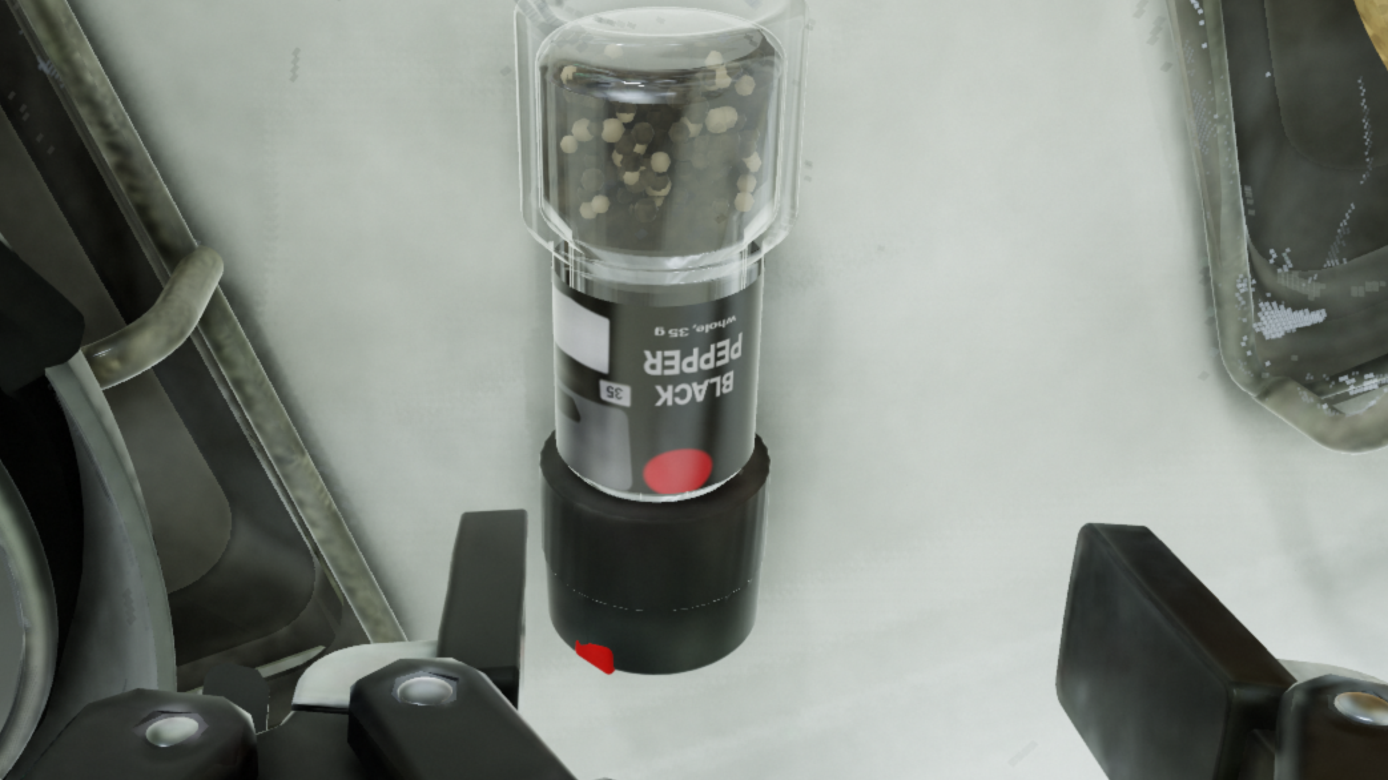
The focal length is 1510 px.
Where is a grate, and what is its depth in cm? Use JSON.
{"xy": [85, 77], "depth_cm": 24.0}
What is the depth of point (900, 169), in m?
0.269
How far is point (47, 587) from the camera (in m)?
0.207
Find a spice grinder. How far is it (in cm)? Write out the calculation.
Location: (622, 140)
Opposite edges: (536, 238), (795, 223)
Size in pixels = sqrt((795 - 536)**2 + (238 - 223)**2) = 259 px
Real size ~ 4.0 cm
Depth = focal length * real size / size in pixels = 1510 * 4.0 / 259 = 23.3 cm
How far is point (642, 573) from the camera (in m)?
0.258
